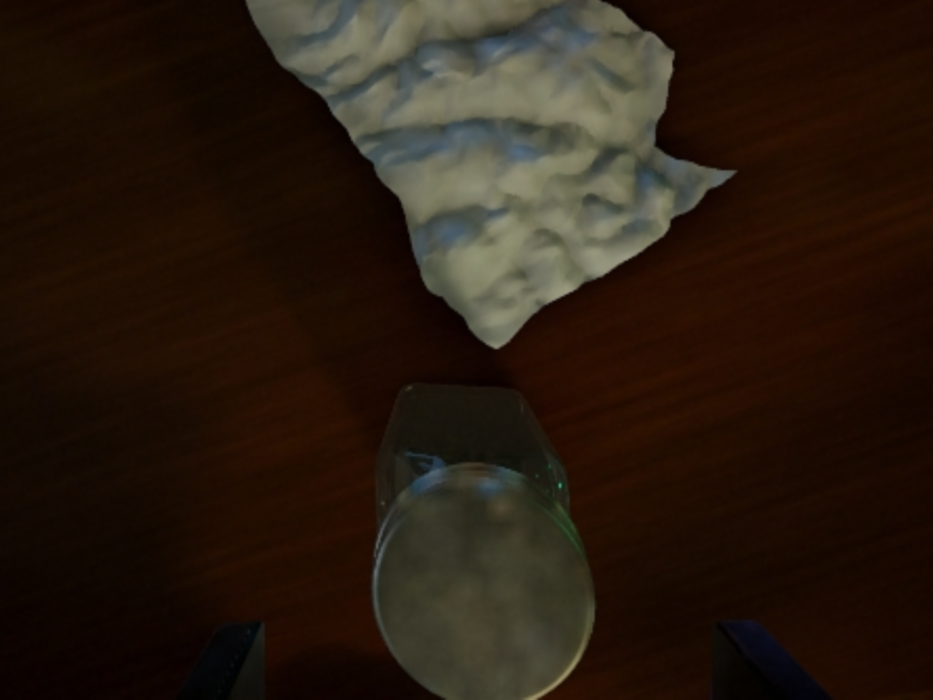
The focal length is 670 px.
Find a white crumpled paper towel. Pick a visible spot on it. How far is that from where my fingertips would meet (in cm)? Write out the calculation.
Where the fingertips would meet: pixel (482, 648), depth: about 11.8 cm
White crumpled paper towel: pixel (530, 152), depth: about 20.7 cm
Ahead = object depth - fingertip depth = 20.7 - 11.8 = 8.9 cm
Right of the fingertips: about 2.3 cm
Down from the fingertips: about -11.1 cm
Straight-line distance = sqrt(ahead^2 + right^2 + down^2) = sqrt(8.9^2 + 2.3^2 + (-11.1)^2) = 14.4 cm
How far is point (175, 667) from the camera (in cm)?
24.0
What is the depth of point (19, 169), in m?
0.231
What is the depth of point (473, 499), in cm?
12.9
